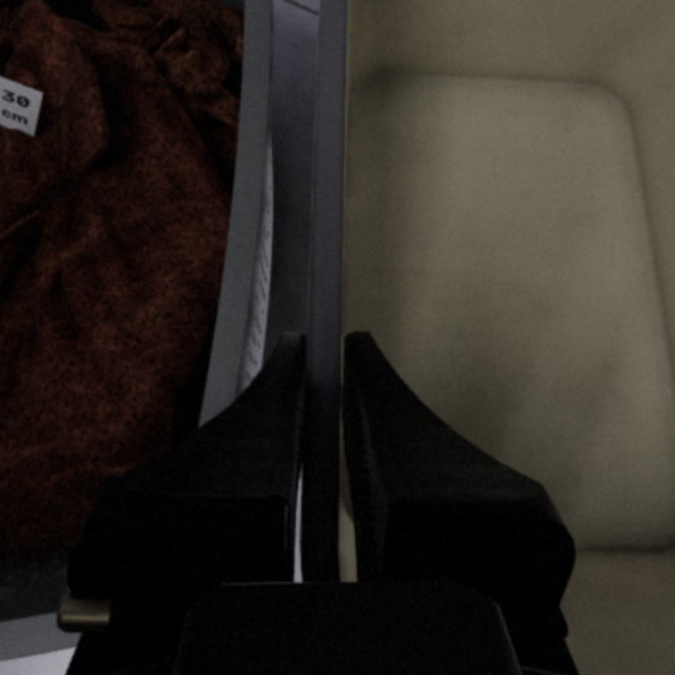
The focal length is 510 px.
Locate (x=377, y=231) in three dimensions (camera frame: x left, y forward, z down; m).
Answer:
(-0.027, 0.338, -0.072)

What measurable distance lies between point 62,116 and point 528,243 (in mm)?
287

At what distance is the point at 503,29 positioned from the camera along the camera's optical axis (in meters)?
0.328

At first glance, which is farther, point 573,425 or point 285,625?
point 573,425

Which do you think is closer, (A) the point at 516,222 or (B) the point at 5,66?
(B) the point at 5,66

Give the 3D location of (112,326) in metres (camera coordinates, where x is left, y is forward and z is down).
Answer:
(0.104, 0.229, -0.005)

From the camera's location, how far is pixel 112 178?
0.246m

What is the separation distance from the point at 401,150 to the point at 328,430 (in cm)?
29.7

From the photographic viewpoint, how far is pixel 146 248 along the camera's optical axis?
0.238 meters

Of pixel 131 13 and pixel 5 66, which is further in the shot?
pixel 131 13

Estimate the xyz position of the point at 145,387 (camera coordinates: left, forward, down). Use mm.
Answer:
(86, 226, 22)

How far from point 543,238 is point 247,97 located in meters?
0.239

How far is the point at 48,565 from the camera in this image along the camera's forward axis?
0.684 ft

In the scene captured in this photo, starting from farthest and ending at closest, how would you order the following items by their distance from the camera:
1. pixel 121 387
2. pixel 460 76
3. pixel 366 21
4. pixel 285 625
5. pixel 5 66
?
1. pixel 460 76
2. pixel 366 21
3. pixel 5 66
4. pixel 121 387
5. pixel 285 625

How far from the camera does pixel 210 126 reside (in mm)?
299

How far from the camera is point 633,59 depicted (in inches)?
13.54

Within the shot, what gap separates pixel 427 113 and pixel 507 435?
23.0 centimetres

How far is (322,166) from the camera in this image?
0.374 ft

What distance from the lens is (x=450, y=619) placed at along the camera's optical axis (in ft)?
0.105

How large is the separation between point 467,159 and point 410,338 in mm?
138

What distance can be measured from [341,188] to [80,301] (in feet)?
0.569

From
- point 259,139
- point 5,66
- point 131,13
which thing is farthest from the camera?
point 131,13

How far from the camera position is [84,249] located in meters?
0.242
